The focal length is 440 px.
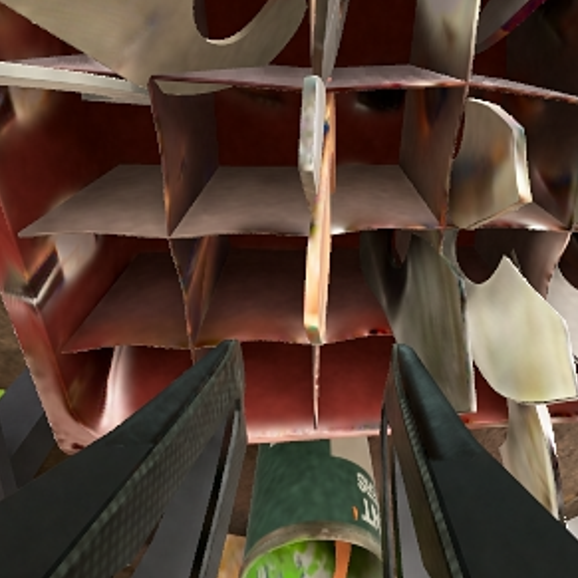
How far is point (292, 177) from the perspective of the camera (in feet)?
0.824

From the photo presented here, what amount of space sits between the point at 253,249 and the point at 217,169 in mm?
59

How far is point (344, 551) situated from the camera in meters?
0.563

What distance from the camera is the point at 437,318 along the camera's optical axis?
180 mm

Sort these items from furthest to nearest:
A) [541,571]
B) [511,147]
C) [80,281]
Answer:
[80,281]
[511,147]
[541,571]

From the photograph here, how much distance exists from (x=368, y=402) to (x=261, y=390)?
0.064m

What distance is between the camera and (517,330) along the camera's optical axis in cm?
17.9

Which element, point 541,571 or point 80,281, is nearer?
point 541,571

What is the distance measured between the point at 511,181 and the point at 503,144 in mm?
14

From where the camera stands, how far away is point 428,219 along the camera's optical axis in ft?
0.616

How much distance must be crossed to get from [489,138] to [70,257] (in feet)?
0.638

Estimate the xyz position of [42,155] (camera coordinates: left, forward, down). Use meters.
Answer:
(0.100, 0.206, -0.058)

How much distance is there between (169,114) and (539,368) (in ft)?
0.584

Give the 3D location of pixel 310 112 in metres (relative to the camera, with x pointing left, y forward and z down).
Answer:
(-0.006, 0.105, -0.044)

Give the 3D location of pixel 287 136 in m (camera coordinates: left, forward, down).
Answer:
(-0.001, 0.263, -0.093)

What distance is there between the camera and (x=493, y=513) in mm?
47

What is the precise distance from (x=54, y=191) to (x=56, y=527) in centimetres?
19.4

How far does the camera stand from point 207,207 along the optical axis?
213 mm

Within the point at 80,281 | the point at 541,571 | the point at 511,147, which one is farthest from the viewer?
the point at 80,281

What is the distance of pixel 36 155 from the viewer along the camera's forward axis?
202 mm

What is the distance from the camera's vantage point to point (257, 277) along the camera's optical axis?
0.885 ft

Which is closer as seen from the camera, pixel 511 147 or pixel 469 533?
pixel 469 533
